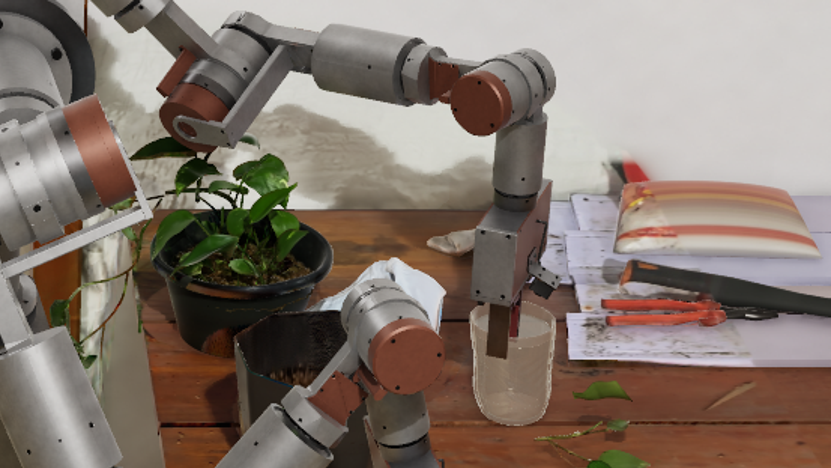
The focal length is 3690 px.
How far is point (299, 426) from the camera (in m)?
3.181
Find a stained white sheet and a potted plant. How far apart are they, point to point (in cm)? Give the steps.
Stained white sheet: pixel (583, 297), depth ≈ 424.3 cm
Potted plant: pixel (263, 246), depth ≈ 410.4 cm
Offset across the image ≈ 37.0 cm
Depth offset = 424.3 - 410.4 = 13.9 cm
Total distance = √(offset across the image² + depth offset²) = √(37.0² + 13.9²) = 39.5 cm
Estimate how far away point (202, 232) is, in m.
4.160
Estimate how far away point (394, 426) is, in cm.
324.3
